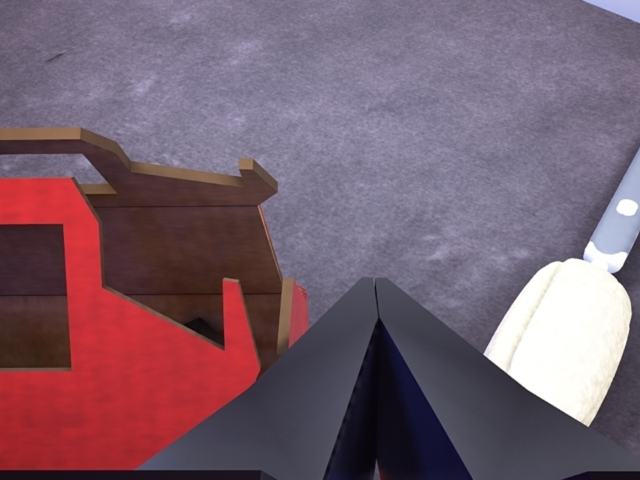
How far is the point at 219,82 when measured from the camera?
25.03 inches

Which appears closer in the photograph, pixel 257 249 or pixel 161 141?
pixel 257 249

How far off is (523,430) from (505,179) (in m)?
0.483

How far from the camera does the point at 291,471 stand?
2.97 inches

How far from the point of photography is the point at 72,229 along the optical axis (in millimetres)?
192

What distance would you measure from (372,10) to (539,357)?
383 mm

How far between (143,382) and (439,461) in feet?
0.402

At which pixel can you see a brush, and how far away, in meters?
[569,324], 0.395 meters

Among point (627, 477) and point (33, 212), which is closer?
point (627, 477)

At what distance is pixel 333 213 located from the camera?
1.762 ft

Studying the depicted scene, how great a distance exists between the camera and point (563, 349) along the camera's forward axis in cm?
38.5

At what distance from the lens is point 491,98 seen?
0.613 metres

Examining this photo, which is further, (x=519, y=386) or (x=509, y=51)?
(x=509, y=51)

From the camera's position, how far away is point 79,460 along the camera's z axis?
0.200 m

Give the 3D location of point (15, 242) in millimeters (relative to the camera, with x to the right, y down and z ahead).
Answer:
(-81, 1, 262)

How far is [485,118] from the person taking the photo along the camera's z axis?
598 millimetres

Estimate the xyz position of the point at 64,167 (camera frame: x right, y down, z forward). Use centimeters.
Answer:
(-15.0, -4.2, 57.4)

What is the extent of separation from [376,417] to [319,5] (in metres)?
0.622
